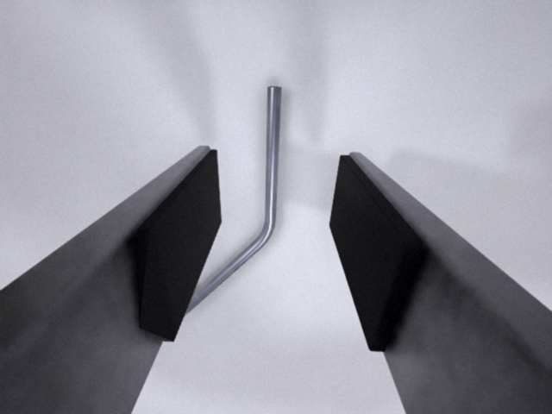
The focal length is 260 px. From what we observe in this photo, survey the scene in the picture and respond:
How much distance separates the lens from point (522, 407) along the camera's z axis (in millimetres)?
24

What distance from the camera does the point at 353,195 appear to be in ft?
0.231

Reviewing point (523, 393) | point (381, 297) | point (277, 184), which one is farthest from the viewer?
point (277, 184)

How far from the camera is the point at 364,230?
61 mm

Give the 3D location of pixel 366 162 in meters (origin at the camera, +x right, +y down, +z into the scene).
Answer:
(0.027, -0.013, 0.077)

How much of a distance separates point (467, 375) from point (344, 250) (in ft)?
0.151

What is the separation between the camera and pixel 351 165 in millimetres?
77

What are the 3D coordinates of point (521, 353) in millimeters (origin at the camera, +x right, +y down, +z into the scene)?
(24, 14, 25)

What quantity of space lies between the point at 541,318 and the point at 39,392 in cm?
5.2

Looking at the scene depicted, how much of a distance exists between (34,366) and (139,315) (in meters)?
0.019

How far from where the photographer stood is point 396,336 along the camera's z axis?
1.94 inches

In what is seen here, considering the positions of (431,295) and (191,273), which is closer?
(431,295)

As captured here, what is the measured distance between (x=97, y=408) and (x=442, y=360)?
0.047 metres

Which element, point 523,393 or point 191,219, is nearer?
point 523,393

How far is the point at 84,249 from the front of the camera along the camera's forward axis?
1.38 inches

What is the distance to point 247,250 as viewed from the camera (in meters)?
0.145

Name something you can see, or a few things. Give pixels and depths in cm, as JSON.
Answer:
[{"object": "silver metal straw", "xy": [270, 166], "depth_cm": 12.1}]

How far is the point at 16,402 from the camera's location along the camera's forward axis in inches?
0.92
